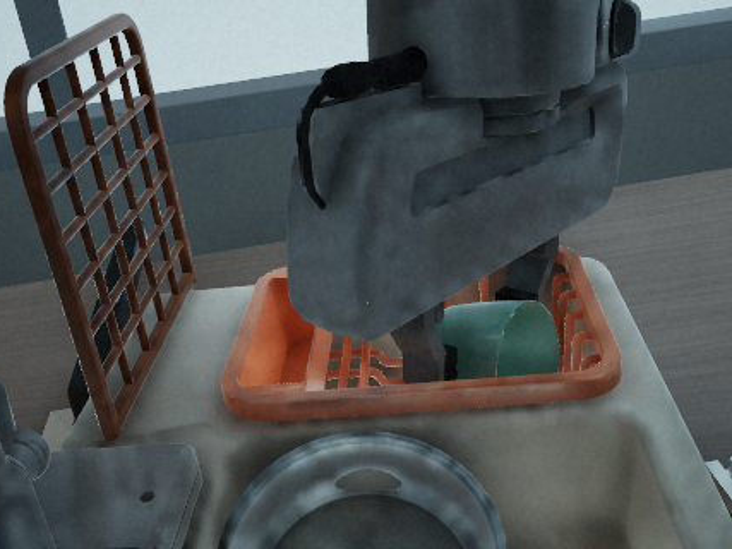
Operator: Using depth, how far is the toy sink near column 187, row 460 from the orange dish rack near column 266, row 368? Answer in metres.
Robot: The segment joining the toy sink near column 187, row 460 and the orange dish rack near column 266, row 368 has a length of 0.106 meters.
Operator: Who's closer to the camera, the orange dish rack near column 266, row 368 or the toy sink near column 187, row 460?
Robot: Of the toy sink near column 187, row 460 and the orange dish rack near column 266, row 368, the one nearer the lens is the toy sink.
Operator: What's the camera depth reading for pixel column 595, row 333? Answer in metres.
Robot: The camera is separated from pixel column 595, row 333 by 0.347 meters.
